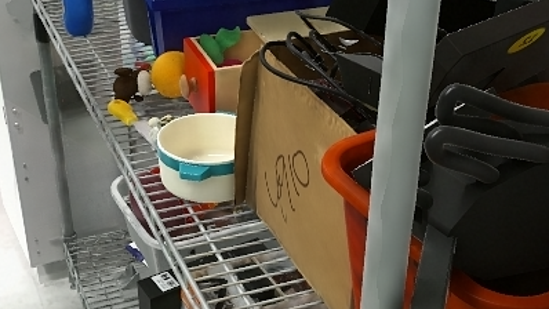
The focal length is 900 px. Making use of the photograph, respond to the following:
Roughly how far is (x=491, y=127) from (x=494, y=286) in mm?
132

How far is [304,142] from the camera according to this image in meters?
0.872

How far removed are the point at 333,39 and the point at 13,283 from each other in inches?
54.44

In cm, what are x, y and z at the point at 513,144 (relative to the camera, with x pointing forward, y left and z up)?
(56.6, -14.9, 0.6)

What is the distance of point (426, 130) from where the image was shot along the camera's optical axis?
637 mm

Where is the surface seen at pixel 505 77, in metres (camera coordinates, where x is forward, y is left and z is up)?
(0.839, -0.212, 0.070)

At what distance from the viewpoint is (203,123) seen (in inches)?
44.58

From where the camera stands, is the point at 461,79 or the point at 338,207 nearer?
the point at 461,79

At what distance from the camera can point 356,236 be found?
2.396 feet

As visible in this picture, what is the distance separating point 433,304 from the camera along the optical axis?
0.532m

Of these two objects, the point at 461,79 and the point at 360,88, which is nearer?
the point at 461,79

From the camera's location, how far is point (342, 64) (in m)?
0.808

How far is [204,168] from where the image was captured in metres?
1.019

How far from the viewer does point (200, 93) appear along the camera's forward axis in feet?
3.934

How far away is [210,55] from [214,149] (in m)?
0.149
